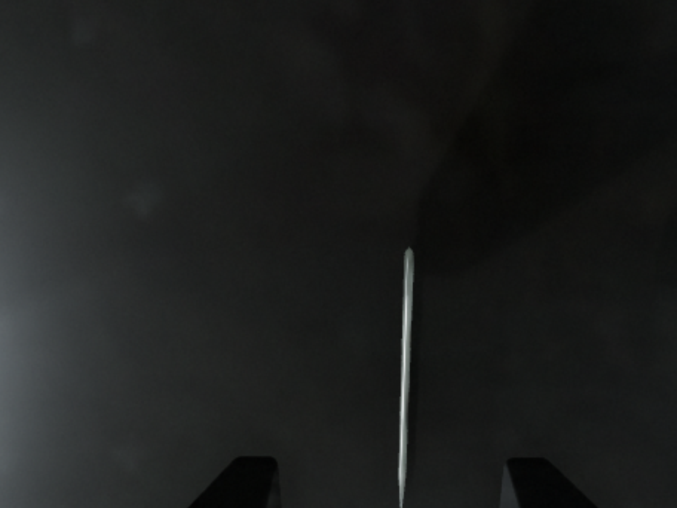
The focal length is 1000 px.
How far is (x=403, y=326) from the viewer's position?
10.7 cm

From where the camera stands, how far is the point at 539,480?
88 mm

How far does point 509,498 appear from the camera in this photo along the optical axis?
0.294 feet

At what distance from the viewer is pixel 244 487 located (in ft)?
0.286

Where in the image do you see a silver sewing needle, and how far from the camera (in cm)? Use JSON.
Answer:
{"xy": [407, 277], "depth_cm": 10.3}

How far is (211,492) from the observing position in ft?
0.283

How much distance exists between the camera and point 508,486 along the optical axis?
0.091 meters

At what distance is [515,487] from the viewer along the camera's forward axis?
0.087m

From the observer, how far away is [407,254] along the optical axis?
0.102 meters
